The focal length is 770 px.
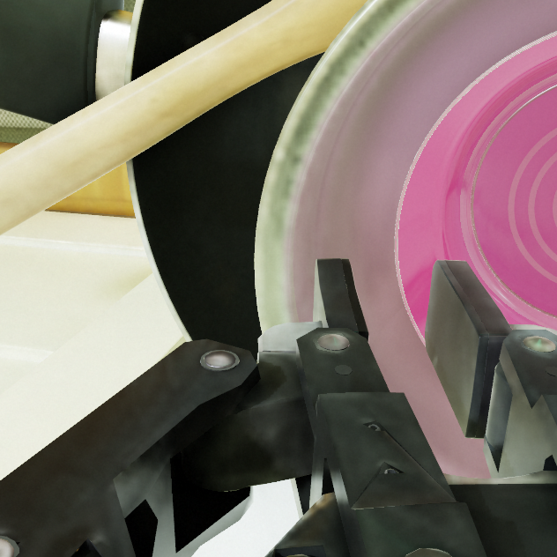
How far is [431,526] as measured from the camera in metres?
0.08

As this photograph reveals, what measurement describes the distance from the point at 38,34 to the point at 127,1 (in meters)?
1.10

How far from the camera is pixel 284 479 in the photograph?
12.3 centimetres

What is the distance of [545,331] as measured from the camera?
0.429ft

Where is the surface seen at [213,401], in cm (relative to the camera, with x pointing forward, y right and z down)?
(11.0, -0.9, 1.8)

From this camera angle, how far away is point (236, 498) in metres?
0.12

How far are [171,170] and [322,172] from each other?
0.07 meters

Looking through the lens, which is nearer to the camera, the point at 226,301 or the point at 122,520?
the point at 122,520

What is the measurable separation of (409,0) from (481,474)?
14.1cm

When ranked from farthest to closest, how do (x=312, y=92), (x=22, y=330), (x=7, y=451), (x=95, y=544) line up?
1. (x=22, y=330)
2. (x=7, y=451)
3. (x=312, y=92)
4. (x=95, y=544)

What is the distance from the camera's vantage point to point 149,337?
0.62m

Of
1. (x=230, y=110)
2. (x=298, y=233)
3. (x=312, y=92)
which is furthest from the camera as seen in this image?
(x=230, y=110)

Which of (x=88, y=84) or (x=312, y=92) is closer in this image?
(x=312, y=92)

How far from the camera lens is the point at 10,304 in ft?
3.42

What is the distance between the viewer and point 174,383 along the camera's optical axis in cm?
11.2

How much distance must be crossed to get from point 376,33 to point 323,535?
0.365 ft

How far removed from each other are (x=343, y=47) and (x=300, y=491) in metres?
0.09

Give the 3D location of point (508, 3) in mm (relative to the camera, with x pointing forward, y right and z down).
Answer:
(212, 63, -75)

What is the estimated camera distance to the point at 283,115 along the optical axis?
0.880ft

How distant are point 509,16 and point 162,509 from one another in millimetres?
175

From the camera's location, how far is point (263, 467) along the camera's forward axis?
121 millimetres

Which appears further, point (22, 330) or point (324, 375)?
point (22, 330)

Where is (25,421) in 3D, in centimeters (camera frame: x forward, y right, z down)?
(50.2, -16.6, 9.4)
